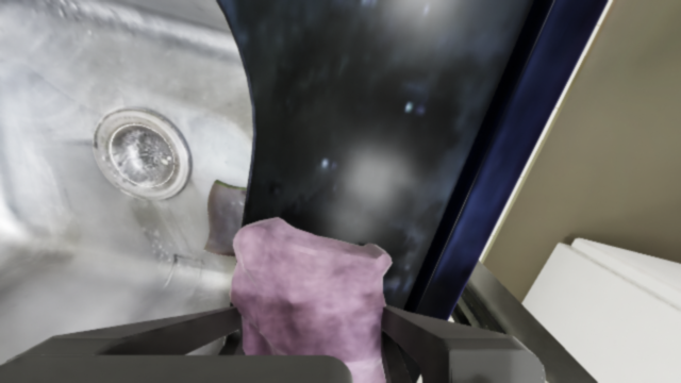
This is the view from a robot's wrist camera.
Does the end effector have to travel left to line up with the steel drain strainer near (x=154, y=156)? yes
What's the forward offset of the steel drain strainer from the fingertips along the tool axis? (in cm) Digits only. 20.0
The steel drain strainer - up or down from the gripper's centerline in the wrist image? up
